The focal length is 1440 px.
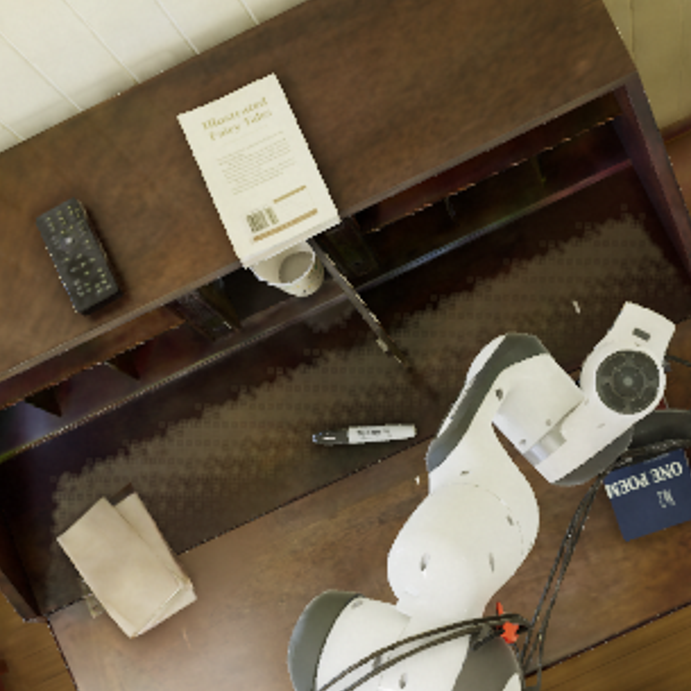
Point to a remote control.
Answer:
[82, 241]

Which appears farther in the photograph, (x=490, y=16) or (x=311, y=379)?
(x=311, y=379)

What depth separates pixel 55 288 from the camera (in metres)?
1.763

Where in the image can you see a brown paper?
[150,569]

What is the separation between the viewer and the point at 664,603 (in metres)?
1.816

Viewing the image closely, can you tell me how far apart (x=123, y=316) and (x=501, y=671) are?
28.08 inches

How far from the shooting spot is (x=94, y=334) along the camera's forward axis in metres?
1.743

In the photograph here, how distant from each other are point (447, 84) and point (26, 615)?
88.5cm

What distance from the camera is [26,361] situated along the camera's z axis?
1.750 meters

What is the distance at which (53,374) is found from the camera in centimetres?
186.9

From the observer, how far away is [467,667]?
4.048 feet

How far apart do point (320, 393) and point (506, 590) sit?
35.9 centimetres

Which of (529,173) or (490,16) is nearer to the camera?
(490,16)

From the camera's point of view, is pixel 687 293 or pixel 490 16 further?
pixel 687 293

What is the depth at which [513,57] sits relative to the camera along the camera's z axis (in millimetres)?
1704

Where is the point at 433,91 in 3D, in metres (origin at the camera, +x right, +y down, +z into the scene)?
(0.105, -0.299, 1.716)

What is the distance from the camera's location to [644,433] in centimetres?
166.3

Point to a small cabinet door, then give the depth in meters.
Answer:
(356, 302), 1.707 meters

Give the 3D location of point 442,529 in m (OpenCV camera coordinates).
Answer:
(0.087, 0.165, 1.285)

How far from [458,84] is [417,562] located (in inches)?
26.28
